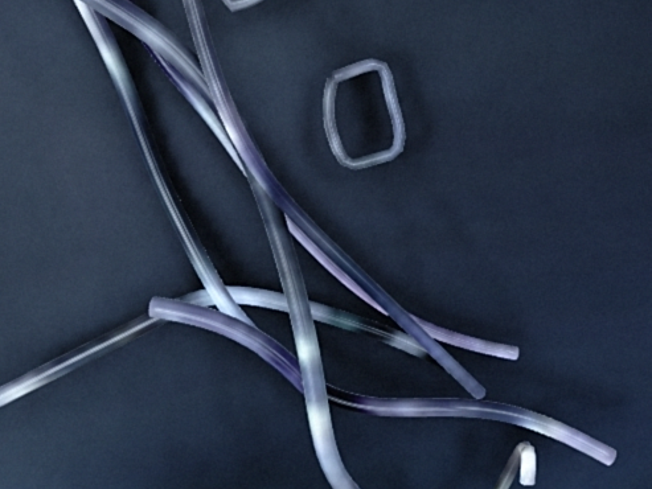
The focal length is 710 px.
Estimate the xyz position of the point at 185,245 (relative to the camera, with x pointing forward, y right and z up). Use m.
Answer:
(0.099, -0.018, 0.000)

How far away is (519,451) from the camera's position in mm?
97

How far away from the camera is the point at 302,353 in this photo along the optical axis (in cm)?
8.2

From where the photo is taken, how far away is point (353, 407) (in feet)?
0.318

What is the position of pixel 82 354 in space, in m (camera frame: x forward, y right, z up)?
(0.104, -0.033, -0.016)

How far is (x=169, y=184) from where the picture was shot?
0.099 meters

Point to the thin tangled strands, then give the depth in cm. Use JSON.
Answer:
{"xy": [200, 74], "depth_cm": 7.4}

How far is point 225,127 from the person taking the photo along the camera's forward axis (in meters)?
0.076

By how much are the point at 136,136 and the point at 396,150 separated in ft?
0.112

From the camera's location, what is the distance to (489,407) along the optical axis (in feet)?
0.307

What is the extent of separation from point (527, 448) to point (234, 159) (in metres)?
0.056

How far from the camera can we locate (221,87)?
7.3 cm

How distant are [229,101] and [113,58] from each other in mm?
27

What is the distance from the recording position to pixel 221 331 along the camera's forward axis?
97mm
